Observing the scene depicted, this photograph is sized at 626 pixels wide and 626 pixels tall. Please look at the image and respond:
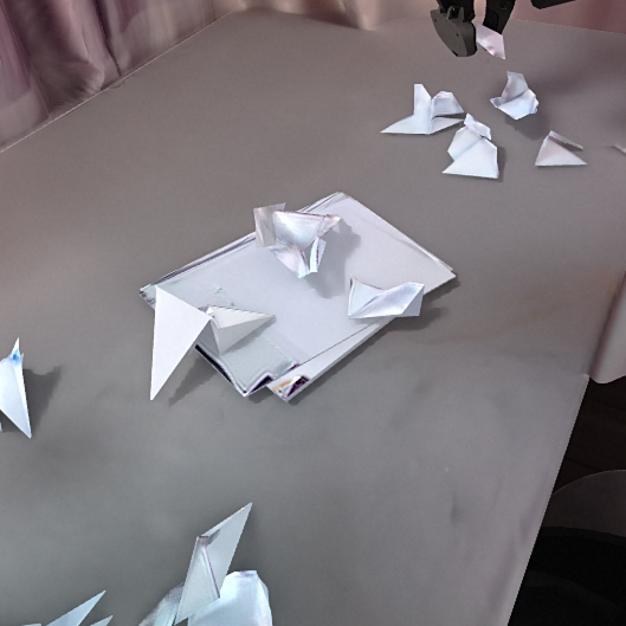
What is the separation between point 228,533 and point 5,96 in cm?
61.3

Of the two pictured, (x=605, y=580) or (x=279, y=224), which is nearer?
(x=279, y=224)

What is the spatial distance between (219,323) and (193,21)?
0.68 metres

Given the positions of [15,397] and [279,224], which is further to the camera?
[279,224]

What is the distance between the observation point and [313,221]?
553mm

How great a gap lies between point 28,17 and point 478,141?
0.56m

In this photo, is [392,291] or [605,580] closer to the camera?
[392,291]

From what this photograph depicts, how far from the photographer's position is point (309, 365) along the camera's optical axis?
497 millimetres

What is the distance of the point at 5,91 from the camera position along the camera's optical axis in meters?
0.76

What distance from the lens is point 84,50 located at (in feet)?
2.67

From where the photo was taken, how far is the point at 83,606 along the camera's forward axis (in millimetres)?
372

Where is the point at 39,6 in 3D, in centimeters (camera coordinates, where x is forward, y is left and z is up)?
(79.1, 32.6, 36.5)

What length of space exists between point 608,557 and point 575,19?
71.3cm

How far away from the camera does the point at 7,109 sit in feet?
2.54

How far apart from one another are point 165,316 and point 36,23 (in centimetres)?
54.7

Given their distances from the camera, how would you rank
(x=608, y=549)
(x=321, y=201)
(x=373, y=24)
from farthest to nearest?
1. (x=373, y=24)
2. (x=608, y=549)
3. (x=321, y=201)

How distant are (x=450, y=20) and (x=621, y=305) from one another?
0.78 meters

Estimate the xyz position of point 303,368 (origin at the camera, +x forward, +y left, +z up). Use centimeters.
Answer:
(49.5, 0.7, -4.1)

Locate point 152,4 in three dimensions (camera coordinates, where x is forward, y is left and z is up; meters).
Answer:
(0.947, 0.229, 0.440)

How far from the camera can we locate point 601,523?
0.81 metres

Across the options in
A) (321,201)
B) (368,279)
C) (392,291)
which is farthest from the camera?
(321,201)

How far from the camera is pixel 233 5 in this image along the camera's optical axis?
3.468 feet

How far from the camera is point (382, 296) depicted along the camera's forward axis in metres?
0.52
